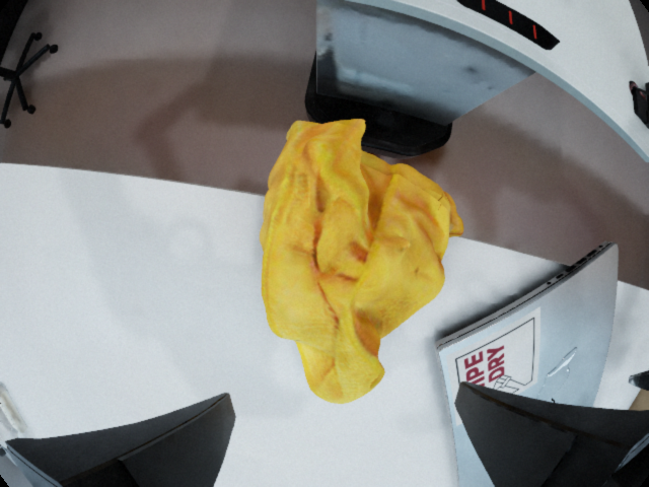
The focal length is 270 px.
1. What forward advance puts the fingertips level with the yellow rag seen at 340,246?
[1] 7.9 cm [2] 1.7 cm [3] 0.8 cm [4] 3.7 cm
4
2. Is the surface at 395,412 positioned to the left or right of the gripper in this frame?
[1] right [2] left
1
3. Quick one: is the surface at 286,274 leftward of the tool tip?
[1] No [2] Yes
2
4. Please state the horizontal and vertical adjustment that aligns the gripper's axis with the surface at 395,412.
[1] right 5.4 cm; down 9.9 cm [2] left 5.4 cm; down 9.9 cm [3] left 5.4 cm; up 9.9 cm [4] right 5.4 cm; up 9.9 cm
1
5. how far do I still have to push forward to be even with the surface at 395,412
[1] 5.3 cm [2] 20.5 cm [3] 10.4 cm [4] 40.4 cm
3
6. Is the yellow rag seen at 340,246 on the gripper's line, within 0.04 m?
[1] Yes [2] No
2
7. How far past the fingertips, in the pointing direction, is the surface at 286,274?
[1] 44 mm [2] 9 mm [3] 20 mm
1
